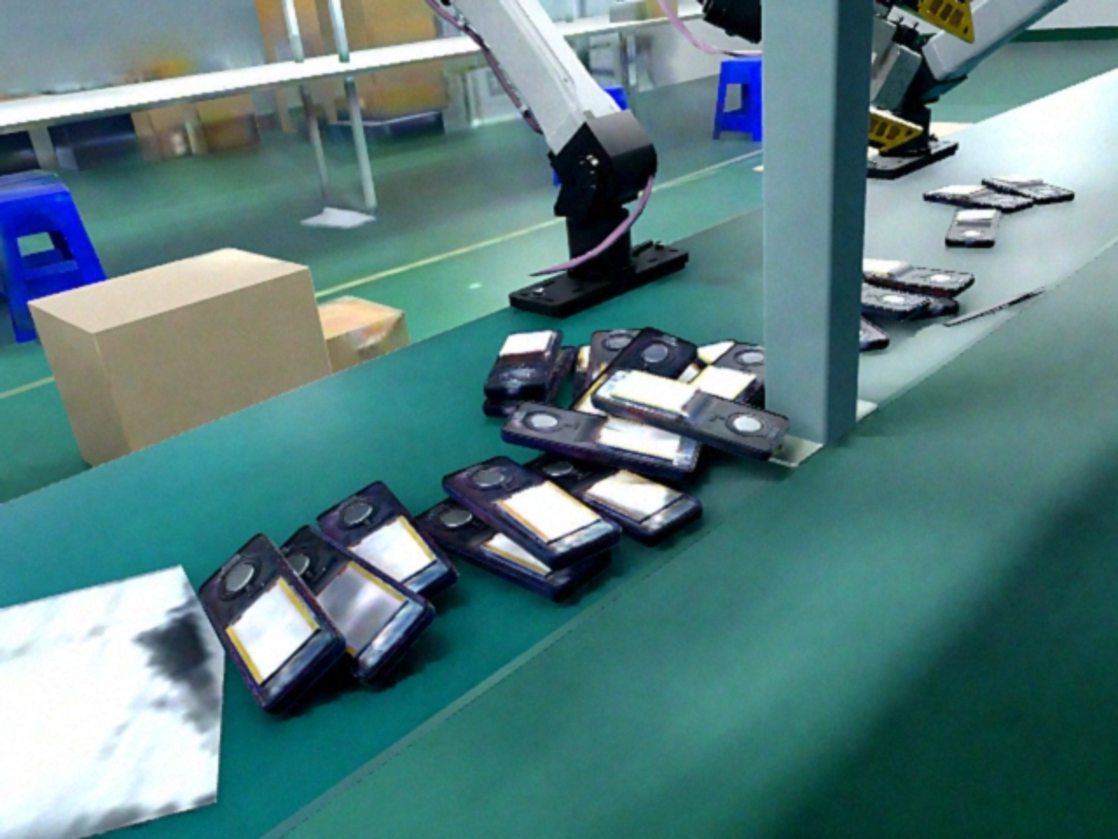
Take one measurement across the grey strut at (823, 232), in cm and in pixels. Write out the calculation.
Physical size ≈ 5.7 cm
Opposite edges: (763, 233), (864, 232)
Size in pixels = sqrt((864 - 763)^2 + (233 - 232)^2) = 101 px
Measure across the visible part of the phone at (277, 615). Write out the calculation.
Physical size ≈ 4.8 cm
Opposite edges: (230, 653), (310, 591)
Size in pixels = sqrt((310 - 230)^2 + (653 - 591)^2) = 101 px
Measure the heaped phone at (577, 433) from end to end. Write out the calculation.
Physical size ≈ 11.9 cm
Opposite edges: (508, 418), (696, 460)
Size in pixels = sqrt((696 - 508)^2 + (460 - 418)^2) = 193 px
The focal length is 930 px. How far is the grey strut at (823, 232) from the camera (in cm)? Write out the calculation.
Distance = focal length * physical size / size in pixels = 930 * 5.7 / 101 = 52.5 cm
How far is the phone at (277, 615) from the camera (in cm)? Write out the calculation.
Distance = focal length * physical size / size in pixels = 930 * 4.8 / 101 = 44.2 cm
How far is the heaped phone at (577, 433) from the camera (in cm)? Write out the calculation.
Distance = focal length * physical size / size in pixels = 930 * 11.9 / 193 = 57.3 cm
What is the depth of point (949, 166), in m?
1.274
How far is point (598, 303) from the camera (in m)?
0.888
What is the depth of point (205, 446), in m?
0.683
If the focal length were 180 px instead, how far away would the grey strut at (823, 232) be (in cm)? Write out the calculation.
Distance = focal length * physical size / size in pixels = 180 * 5.7 / 101 = 10.2 cm
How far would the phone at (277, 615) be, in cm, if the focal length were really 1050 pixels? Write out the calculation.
Distance = focal length * physical size / size in pixels = 1050 * 4.8 / 101 = 49.9 cm
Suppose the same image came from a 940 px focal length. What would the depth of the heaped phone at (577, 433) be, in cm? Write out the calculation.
Distance = focal length * physical size / size in pixels = 940 * 11.9 / 193 = 58.0 cm
